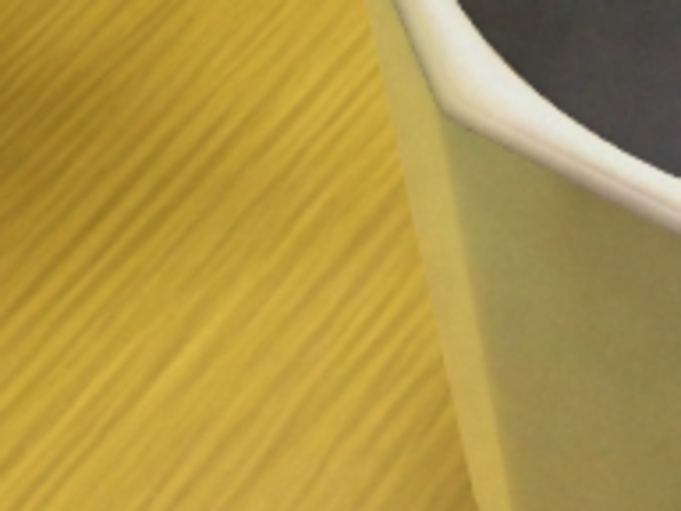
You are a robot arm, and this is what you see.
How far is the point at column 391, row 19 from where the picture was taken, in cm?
About 12.2 cm.
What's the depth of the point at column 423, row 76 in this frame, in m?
It's about 0.114 m away.
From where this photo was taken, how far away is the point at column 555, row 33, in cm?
Its depth is about 17.5 cm.
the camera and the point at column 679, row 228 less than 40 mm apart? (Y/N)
N
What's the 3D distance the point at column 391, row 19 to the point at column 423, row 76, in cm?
The distance is about 1.0 cm.
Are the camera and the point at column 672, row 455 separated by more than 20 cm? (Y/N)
N
